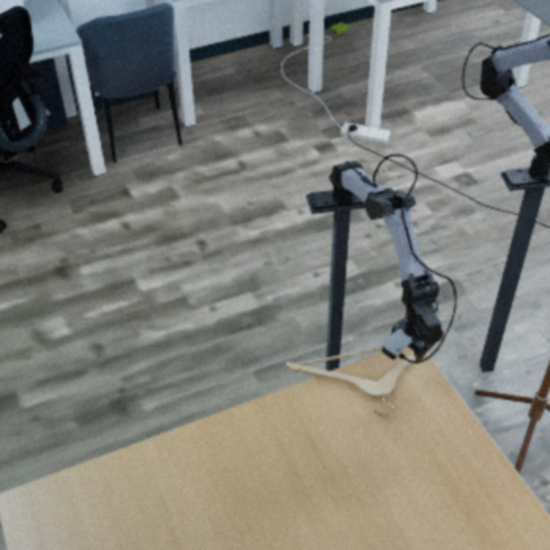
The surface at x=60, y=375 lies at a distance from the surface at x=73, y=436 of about 1.0 ft.
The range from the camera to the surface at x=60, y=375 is 10.9 ft.
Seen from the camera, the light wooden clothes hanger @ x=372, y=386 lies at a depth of 7.6 ft.
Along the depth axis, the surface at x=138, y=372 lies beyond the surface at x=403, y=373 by 3.1 ft.
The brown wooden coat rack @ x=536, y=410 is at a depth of 9.6 ft.
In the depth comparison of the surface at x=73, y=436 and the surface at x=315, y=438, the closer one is the surface at x=315, y=438.
